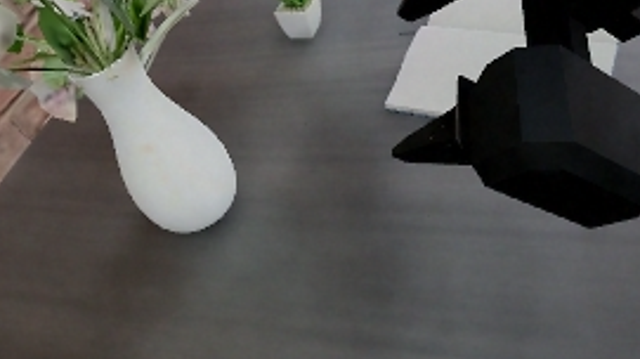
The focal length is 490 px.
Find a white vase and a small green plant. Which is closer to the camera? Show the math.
White vase: pixel (161, 175), depth ≈ 44.0 cm
Small green plant: pixel (296, 20), depth ≈ 67.4 cm
Depths: 44.0 < 67.4
Answer: white vase
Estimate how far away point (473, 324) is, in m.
0.38
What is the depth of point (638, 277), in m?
0.37
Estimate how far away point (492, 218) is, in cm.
43.5
